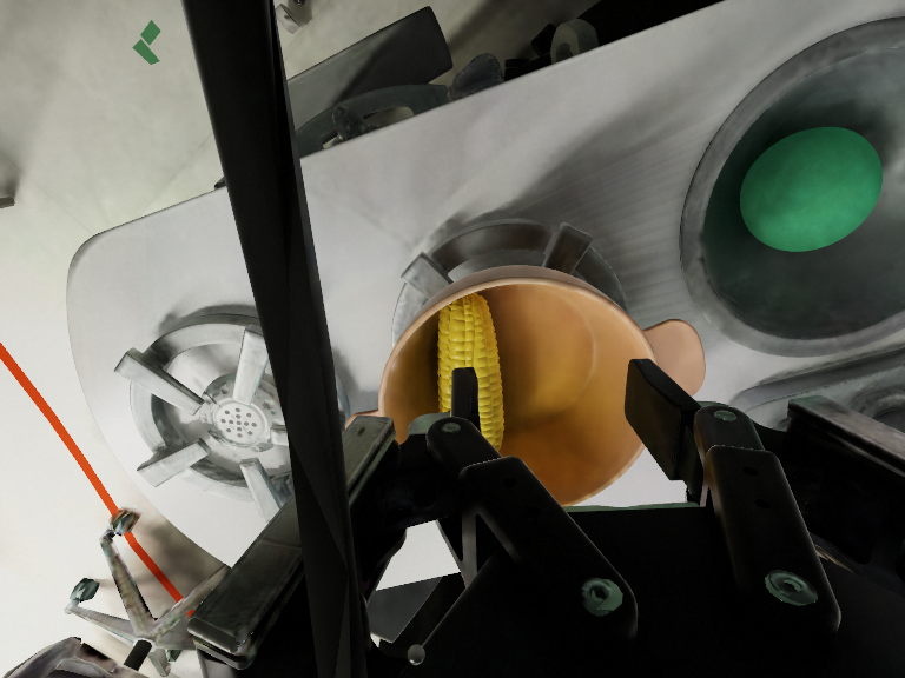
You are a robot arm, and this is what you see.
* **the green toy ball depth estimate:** 24.6 cm
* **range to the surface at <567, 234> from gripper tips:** 9.7 cm
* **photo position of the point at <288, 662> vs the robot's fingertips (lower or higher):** lower
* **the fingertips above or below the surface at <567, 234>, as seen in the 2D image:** below
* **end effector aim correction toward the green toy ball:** 14.9 cm to the right, 6.2 cm up
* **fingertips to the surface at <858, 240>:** 21.2 cm to the right, 2.5 cm up, 14.5 cm forward
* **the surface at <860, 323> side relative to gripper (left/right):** right
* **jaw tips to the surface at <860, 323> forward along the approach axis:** 11.2 cm
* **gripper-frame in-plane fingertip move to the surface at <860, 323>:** 20.0 cm to the right, 1.6 cm down
